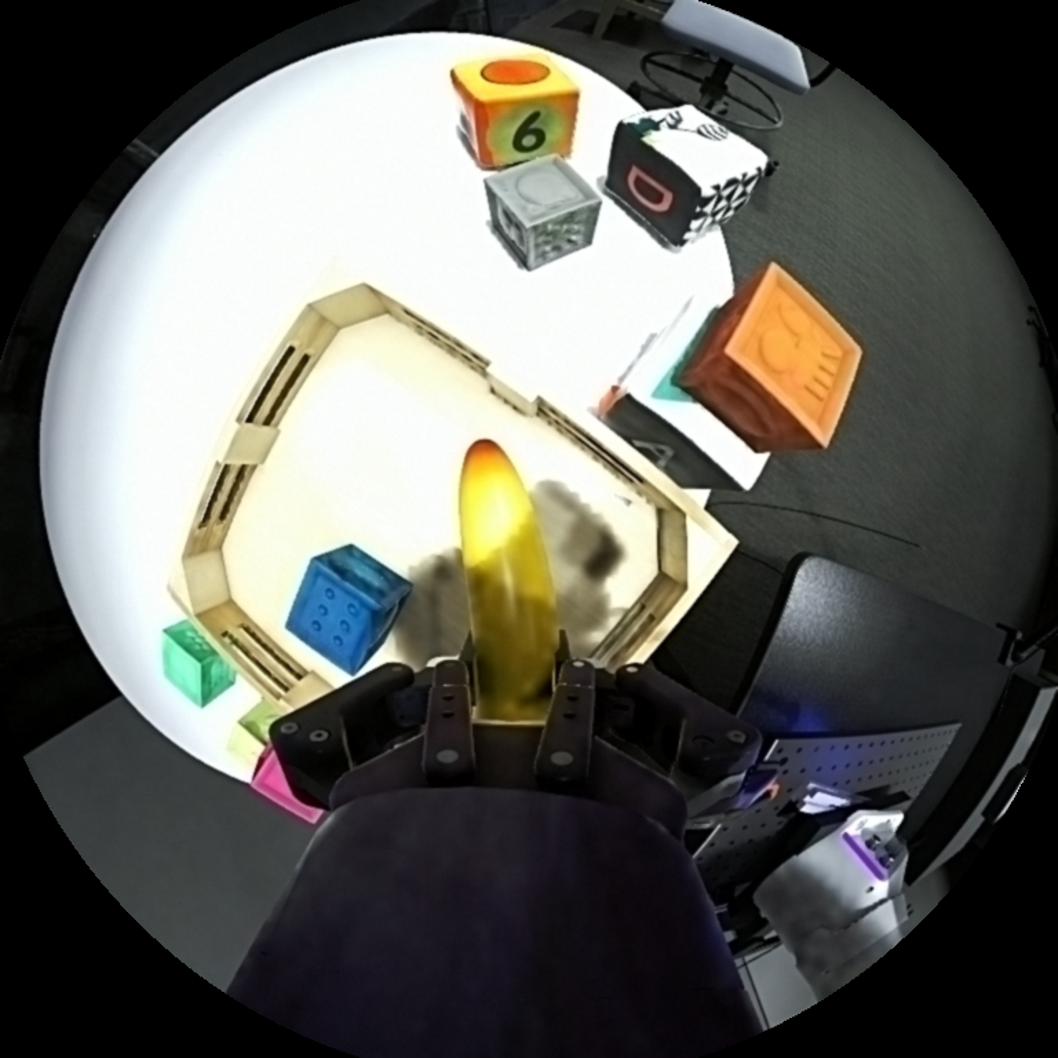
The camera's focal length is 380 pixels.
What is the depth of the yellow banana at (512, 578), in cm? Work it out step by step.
Physical size: about 3.3 cm
Endpoints: (465, 582), (550, 576)
Size in the image = sqrt((550 - 465)^2 + (582 - 576)^2) = 85 px
Depth = focal length * physical size / size in the image = 380 * 3.3 / 85 = 14.8 cm
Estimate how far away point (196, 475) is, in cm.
24.6
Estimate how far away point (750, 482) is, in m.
0.16
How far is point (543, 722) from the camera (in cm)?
10.1
